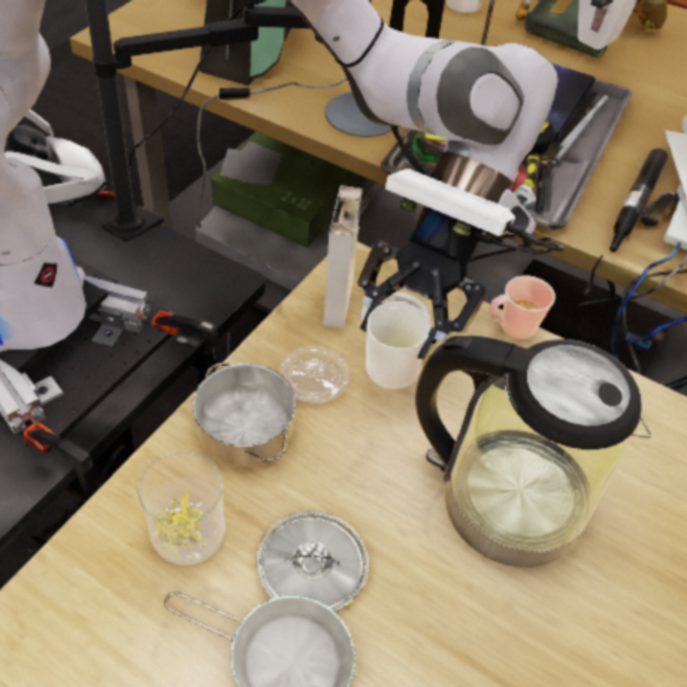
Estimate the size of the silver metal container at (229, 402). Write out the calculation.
Physical size ≈ 12.7 cm
Endpoints: (244, 363), (244, 465)
Size in pixels = 465 − 363 = 102 px
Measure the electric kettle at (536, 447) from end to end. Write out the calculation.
Physical size ≈ 20.8 cm
Endpoints: (422, 367), (602, 494)
Size in pixels = √((602 − 422)² + (494 − 367)²) = 220 px
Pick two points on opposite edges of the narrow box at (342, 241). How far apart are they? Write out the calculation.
Physical size ≈ 18.7 cm
Endpoints: (332, 326), (349, 187)
Size in pixels = √((349 − 332)² + (326 − 187)²) = 140 px
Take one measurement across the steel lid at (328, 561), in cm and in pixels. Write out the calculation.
Physical size ≈ 12.1 cm
Endpoints: (258, 547), (368, 570)
Size in pixels = √((368 − 258)² + (570 − 547)²) = 112 px
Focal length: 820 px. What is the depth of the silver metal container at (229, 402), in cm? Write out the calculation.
Depth = focal length × physical size ÷ size in pixels = 820 × 12.7 ÷ 102 = 102.1 cm
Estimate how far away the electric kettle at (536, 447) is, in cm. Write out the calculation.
Depth = focal length × physical size ÷ size in pixels = 820 × 20.8 ÷ 220 = 77.5 cm
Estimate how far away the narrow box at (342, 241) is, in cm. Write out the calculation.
Depth = focal length × physical size ÷ size in pixels = 820 × 18.7 ÷ 140 = 109.5 cm
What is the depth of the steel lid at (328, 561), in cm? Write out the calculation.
Depth = focal length × physical size ÷ size in pixels = 820 × 12.1 ÷ 112 = 88.6 cm
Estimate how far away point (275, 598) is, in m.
0.838
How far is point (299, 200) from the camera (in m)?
2.128
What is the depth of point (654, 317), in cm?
203.8
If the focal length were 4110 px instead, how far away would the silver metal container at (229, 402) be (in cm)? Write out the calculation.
Depth = focal length × physical size ÷ size in pixels = 4110 × 12.7 ÷ 102 = 511.7 cm
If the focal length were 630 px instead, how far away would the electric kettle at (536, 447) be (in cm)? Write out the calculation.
Depth = focal length × physical size ÷ size in pixels = 630 × 20.8 ÷ 220 = 59.6 cm
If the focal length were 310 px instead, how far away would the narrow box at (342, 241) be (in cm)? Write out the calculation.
Depth = focal length × physical size ÷ size in pixels = 310 × 18.7 ÷ 140 = 41.4 cm
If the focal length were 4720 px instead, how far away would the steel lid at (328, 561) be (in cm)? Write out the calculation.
Depth = focal length × physical size ÷ size in pixels = 4720 × 12.1 ÷ 112 = 509.9 cm
